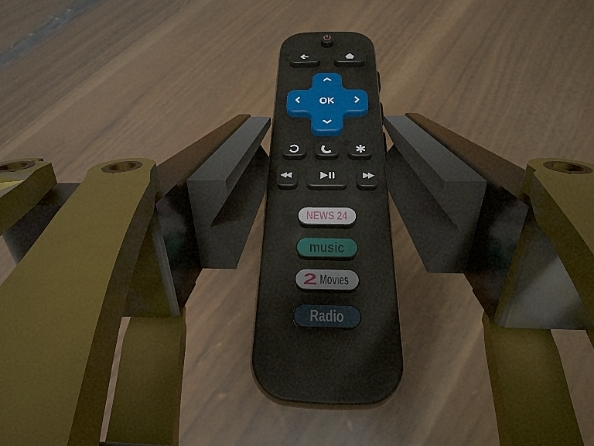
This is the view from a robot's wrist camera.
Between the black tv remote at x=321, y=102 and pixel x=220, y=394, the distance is 12.9 cm.
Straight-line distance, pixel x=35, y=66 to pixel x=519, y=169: 32.0 cm.
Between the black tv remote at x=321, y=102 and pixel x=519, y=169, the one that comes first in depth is pixel x=519, y=169.
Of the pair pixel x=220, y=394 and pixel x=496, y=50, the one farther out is pixel x=496, y=50.
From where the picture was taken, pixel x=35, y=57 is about 25.9 cm away.
